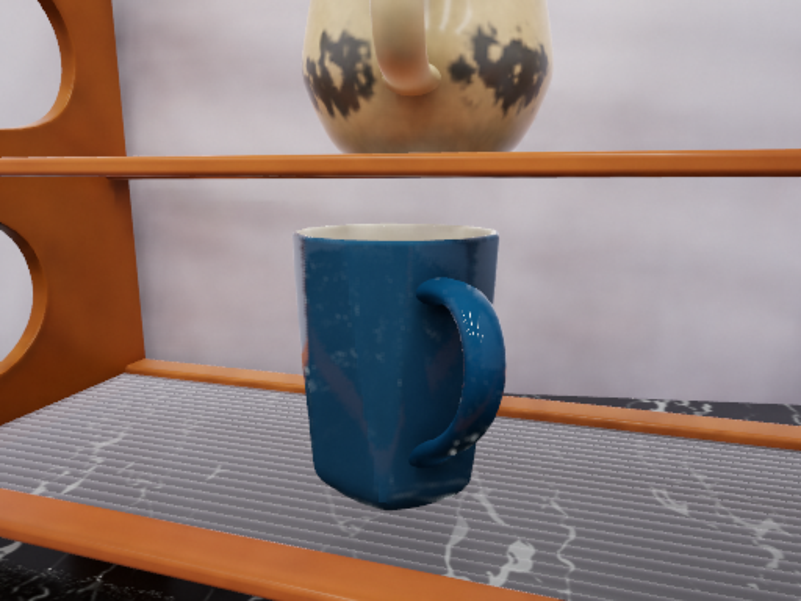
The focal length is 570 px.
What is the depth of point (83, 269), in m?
0.36
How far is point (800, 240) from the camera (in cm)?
37.4
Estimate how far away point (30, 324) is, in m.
0.34
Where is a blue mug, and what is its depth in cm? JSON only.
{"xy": [413, 359], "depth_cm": 20.8}
